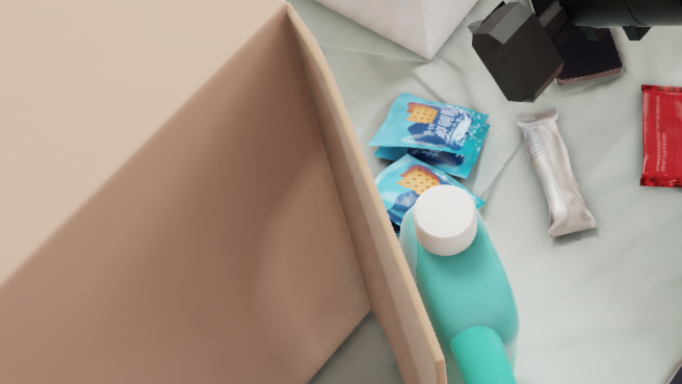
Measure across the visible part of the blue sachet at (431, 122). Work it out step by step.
Physical size ≈ 10.1 cm
Edges: (385, 118), (481, 128)
Size in pixels = √((481 - 385)² + (128 - 118)²) = 97 px
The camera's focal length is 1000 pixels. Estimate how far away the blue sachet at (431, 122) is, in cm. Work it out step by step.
Distance = focal length × physical size / size in pixels = 1000 × 10.1 / 97 = 104.1 cm
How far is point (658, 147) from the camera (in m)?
1.014
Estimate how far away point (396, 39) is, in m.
1.080
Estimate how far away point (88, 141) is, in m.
0.515
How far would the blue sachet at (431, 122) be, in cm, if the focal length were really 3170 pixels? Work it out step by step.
Distance = focal length × physical size / size in pixels = 3170 × 10.1 / 97 = 330.1 cm
